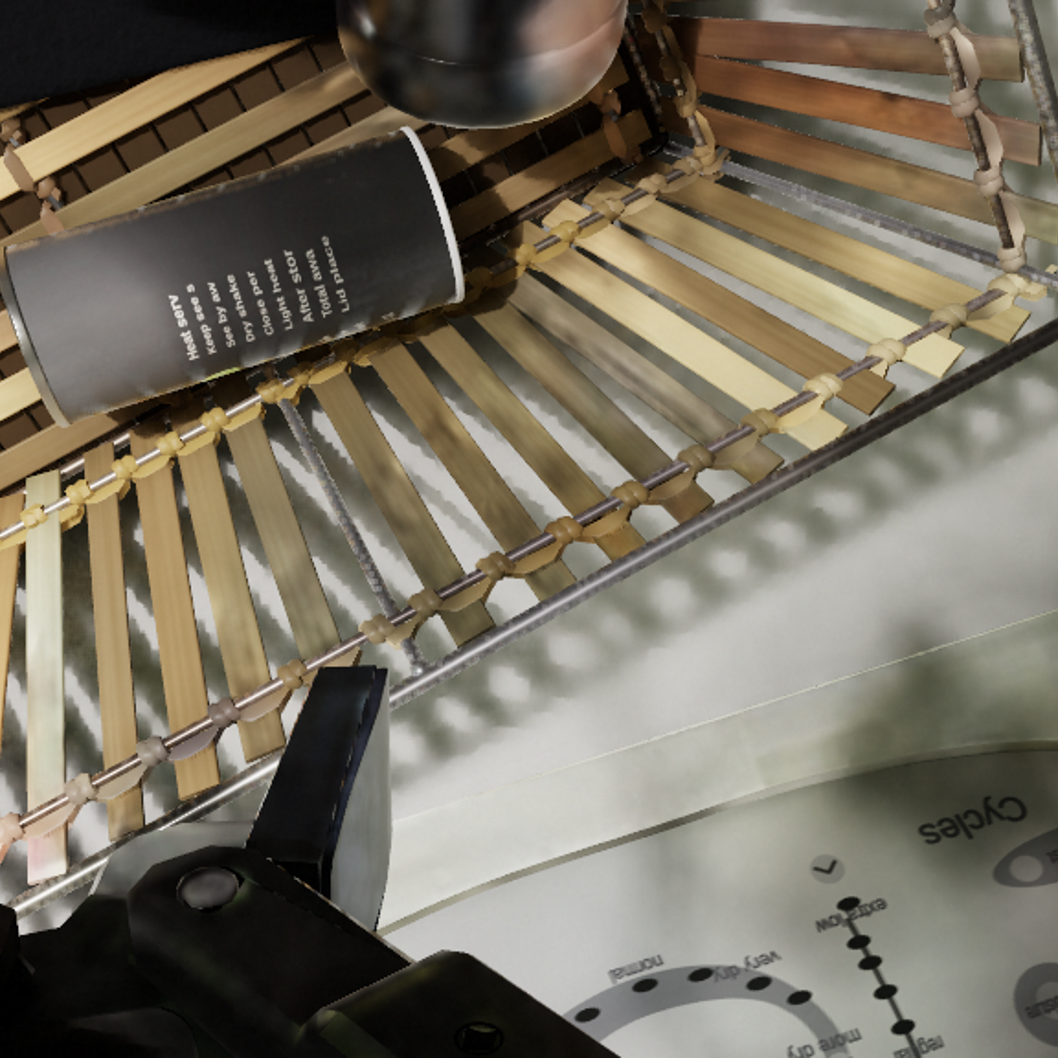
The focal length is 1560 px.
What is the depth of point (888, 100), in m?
0.331
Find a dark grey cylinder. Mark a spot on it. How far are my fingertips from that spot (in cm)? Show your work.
Where the fingertips would meet: pixel (795, 689), depth ≈ 17.1 cm
Dark grey cylinder: pixel (131, 302), depth ≈ 32.2 cm
Ahead = object depth - fingertip depth = 32.2 - 17.1 = 15.1 cm
Right of the fingertips ≈ -11.4 cm
Down from the fingertips ≈ -6.4 cm
Straight-line distance = √(ahead² + right² + down²) = √(15.1² + (-11.4)² + (-6.4)²) = 20.0 cm
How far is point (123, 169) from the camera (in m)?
0.351
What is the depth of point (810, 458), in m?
0.321
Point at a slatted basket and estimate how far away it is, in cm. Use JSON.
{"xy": [37, 153], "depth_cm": 34.1}
